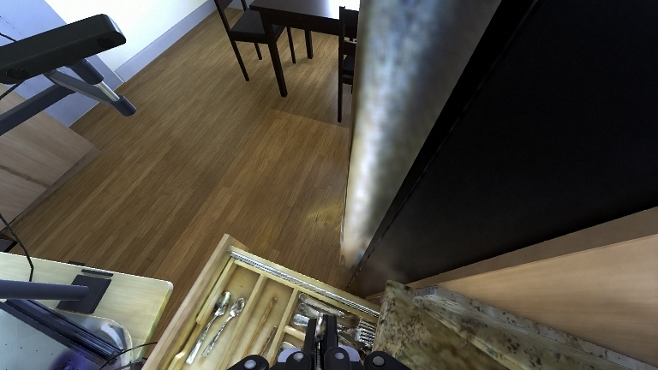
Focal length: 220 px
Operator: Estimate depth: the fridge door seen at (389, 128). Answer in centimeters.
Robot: 14.7 centimeters from the camera.
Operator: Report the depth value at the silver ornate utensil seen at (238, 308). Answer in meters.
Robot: Close to 0.558 meters.
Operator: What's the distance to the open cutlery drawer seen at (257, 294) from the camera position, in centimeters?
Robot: Estimated at 55.5 centimeters.
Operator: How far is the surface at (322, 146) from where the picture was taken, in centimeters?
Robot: Around 182.3 centimeters.
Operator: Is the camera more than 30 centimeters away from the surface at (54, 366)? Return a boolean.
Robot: True
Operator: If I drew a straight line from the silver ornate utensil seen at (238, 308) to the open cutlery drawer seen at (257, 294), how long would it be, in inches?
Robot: About 2.5 inches apart.
